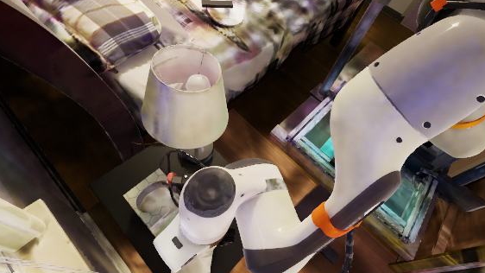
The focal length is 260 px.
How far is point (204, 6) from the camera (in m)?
1.37
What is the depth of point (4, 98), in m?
1.56
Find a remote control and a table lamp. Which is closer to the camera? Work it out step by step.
Remote control: pixel (211, 3), depth ≈ 137.6 cm
Table lamp: pixel (191, 123), depth ≈ 59.3 cm
Comparison: 59.3 < 137.6
Closer: table lamp
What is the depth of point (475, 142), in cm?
53.0
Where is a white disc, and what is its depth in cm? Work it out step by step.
Location: (236, 16)
Opposite edges: (208, 12), (244, 12)
Size in the image = 244 - 208 = 36 px
Actual size ≈ 20.2 cm
Distance = focal length · actual size / size in the image = 260 · 20.2 / 36 = 145.9 cm
